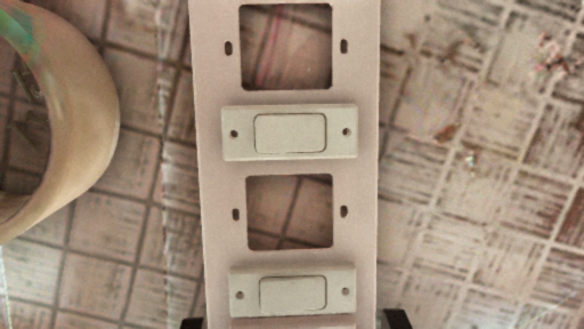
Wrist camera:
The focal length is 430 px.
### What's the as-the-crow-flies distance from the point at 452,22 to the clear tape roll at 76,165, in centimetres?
16.8

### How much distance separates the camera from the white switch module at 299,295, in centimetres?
19.0

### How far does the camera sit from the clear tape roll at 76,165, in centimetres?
16.0

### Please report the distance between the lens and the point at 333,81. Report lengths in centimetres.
18.2

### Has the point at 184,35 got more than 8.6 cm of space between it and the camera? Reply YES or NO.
YES

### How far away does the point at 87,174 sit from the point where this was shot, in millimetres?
177

